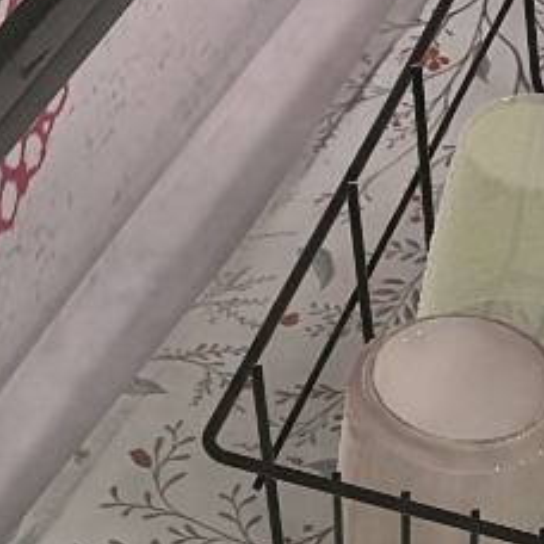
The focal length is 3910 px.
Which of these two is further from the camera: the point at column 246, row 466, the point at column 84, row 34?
the point at column 246, row 466
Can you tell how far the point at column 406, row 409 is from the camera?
4.6 feet
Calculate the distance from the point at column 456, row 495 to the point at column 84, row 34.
1.0 feet
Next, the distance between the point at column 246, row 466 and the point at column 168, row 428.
0.6 feet
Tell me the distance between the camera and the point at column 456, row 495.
4.6 feet
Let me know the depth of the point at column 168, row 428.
5.1 feet
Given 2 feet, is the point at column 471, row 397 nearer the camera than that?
no
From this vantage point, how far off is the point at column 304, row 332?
5.3 feet
